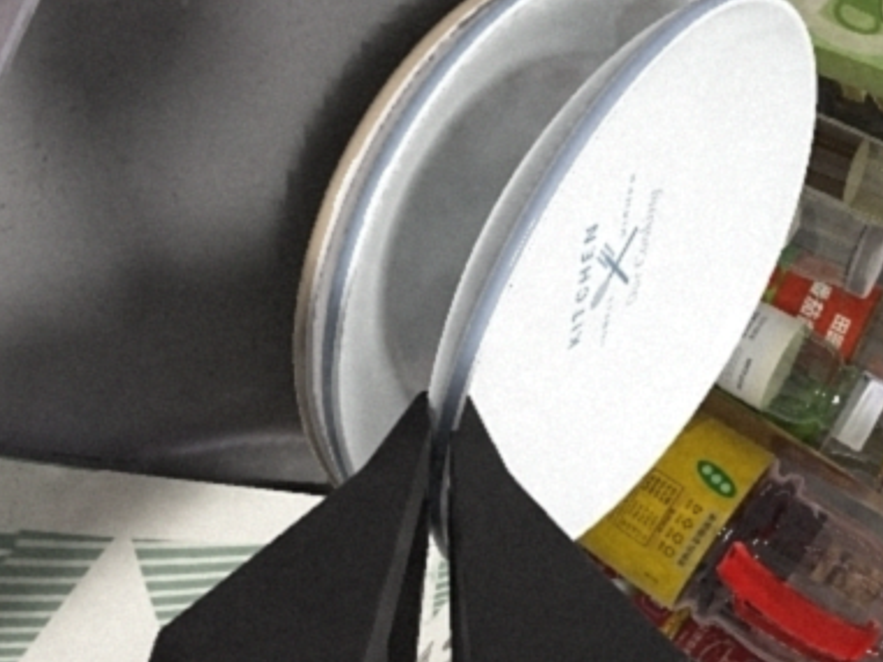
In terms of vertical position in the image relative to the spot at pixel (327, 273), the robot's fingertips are further down.
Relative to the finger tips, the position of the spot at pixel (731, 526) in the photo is lower.
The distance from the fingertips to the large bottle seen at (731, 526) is 0.214 m.
